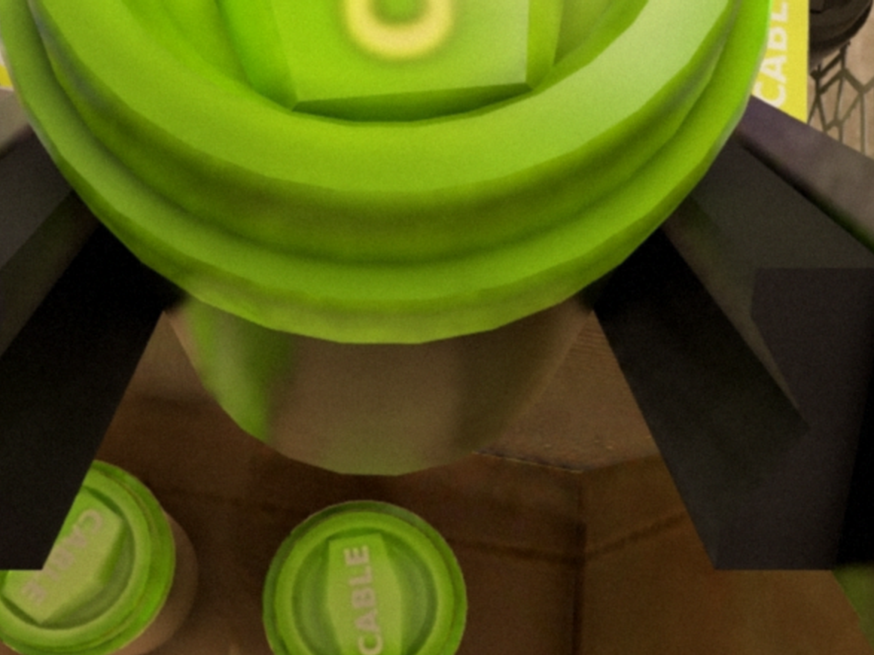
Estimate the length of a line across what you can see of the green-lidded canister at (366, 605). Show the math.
True span ≈ 5.1 cm
Endpoints: (262, 605), (467, 605)
Span in the image = 467 − 262 = 205 px
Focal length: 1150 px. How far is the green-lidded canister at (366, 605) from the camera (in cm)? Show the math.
Distance = focal length × true span / span in the image = 1150 × 5.1 / 205 = 28.6 cm
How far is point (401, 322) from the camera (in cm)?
7.0
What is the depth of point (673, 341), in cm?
9.0
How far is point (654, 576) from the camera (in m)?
0.304
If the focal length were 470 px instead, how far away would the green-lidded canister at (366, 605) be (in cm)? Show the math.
Distance = focal length × true span / span in the image = 470 × 5.1 / 205 = 11.7 cm
